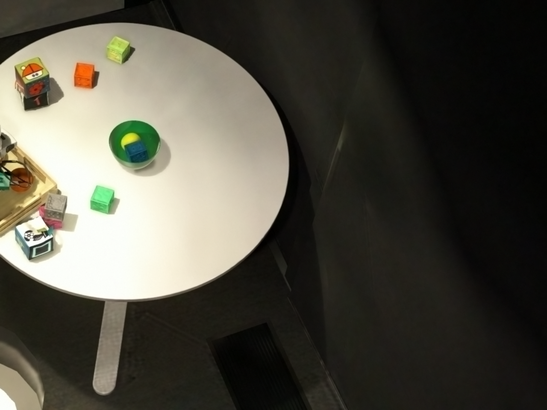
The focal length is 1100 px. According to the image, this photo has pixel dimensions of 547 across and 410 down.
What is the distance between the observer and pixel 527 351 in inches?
97.51

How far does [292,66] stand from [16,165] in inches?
34.95

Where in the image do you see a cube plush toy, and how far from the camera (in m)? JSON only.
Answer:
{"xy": [36, 242], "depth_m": 3.024}

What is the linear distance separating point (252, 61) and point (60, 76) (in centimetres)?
66.9

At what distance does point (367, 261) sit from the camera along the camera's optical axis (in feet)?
10.41

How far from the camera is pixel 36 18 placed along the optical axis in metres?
4.37

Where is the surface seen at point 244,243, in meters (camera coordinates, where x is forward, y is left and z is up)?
(3.201, 0.084, -0.113)

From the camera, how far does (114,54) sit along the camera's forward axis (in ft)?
11.34

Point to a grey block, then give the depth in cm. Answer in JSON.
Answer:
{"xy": [56, 211], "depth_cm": 305.9}

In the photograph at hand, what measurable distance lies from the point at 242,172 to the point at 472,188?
1009 millimetres

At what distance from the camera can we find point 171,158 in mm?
3321

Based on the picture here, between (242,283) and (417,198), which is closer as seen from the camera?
(417,198)

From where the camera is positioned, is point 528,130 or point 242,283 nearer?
point 528,130

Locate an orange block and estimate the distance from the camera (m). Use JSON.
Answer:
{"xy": [85, 72], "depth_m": 3.381}

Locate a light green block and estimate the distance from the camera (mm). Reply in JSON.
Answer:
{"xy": [115, 48], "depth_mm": 3444}

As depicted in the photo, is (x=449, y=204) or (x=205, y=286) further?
(x=205, y=286)

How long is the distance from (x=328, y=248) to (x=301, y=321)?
53.7cm

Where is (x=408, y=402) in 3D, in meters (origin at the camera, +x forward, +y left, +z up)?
(3.217, -0.396, -0.582)

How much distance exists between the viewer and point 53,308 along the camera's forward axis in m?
3.81

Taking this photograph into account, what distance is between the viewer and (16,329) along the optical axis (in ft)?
12.33

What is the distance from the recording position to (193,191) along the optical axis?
327.1 centimetres
